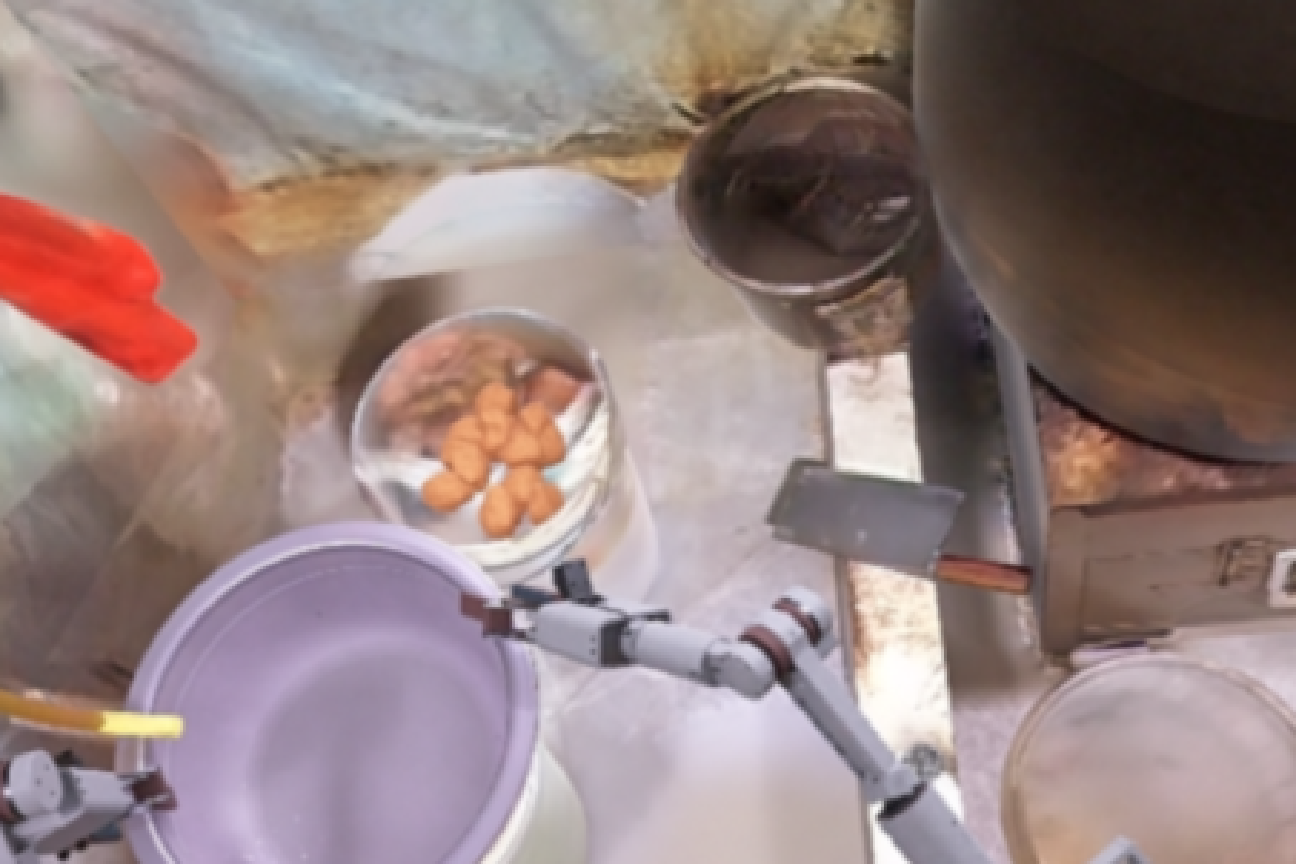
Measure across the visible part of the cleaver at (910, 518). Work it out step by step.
Physical span ≈ 10.8 cm
Edge pixels: (899, 572), (919, 481)
Apparent span = √((919 - 899)² + (572 - 481)²) = 93 px
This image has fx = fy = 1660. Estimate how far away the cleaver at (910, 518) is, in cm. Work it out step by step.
Depth = focal length · physical span / apparent span = 1660 · 10.8 / 93 = 192.8 cm
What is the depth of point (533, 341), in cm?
184.6
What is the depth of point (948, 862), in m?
1.281
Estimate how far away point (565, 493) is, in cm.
180.0
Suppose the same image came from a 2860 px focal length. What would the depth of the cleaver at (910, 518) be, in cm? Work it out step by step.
Depth = focal length · physical span / apparent span = 2860 · 10.8 / 93 = 332.1 cm
